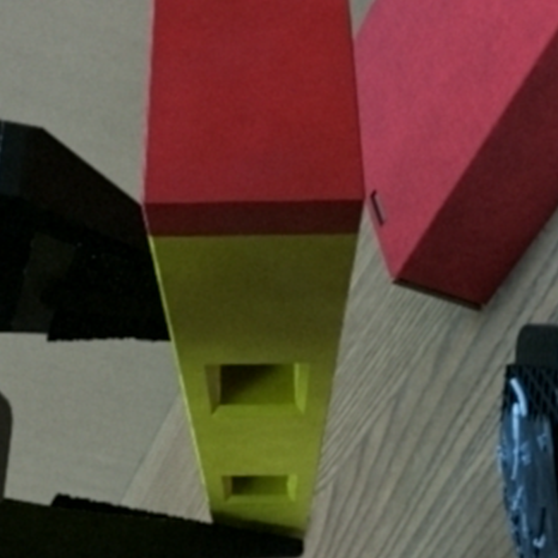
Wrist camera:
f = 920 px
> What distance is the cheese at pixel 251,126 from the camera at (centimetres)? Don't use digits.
eight centimetres
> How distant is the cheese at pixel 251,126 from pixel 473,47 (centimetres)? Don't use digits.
twenty-nine centimetres
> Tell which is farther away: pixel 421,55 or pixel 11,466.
pixel 11,466
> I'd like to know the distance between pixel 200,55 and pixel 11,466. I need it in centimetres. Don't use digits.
seventy-eight centimetres
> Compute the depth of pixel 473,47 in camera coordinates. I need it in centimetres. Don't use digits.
thirty-five centimetres
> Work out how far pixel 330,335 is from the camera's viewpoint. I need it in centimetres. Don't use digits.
eleven centimetres
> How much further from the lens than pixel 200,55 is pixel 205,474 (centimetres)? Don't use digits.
seven centimetres
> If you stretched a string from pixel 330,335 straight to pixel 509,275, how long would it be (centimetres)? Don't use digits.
twenty-seven centimetres
